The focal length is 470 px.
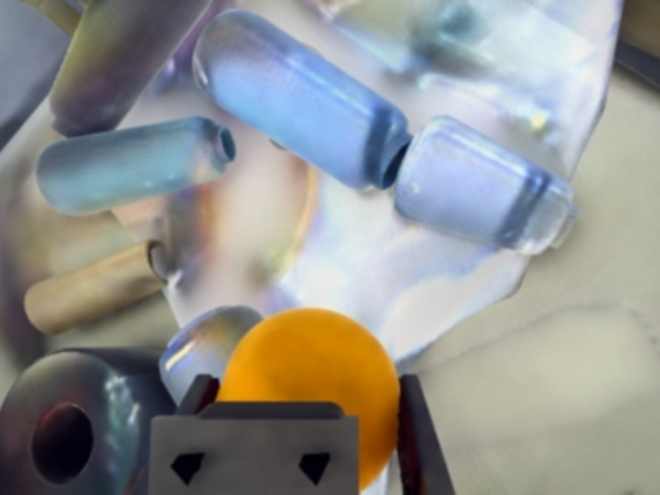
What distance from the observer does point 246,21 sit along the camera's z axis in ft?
0.807

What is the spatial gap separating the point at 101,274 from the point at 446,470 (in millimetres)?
224

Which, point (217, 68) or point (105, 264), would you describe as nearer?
point (217, 68)

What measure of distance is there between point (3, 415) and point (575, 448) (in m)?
0.273

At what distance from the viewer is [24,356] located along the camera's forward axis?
312 millimetres

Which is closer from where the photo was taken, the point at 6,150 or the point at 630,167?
the point at 630,167

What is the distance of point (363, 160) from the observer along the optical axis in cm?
22.1

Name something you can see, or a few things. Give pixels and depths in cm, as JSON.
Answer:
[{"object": "pale blue tapered cylinder", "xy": [448, 161], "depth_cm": 20.0}, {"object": "cardboard core", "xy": [124, 275], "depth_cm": 26.4}, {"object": "teal blue cylinder", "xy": [90, 164], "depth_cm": 26.8}]

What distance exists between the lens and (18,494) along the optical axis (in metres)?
0.222

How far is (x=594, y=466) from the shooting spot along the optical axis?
205 millimetres

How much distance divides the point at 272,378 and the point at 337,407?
5.4cm

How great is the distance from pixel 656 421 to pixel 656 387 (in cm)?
1.5

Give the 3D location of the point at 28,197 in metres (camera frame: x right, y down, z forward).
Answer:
(-0.215, -0.036, 0.338)

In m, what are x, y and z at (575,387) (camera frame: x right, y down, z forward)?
(0.114, 0.065, 0.213)

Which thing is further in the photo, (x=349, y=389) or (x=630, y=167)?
(x=630, y=167)

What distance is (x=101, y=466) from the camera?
0.212 metres

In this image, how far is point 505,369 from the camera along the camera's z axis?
224 mm

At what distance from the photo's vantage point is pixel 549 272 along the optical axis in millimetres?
226
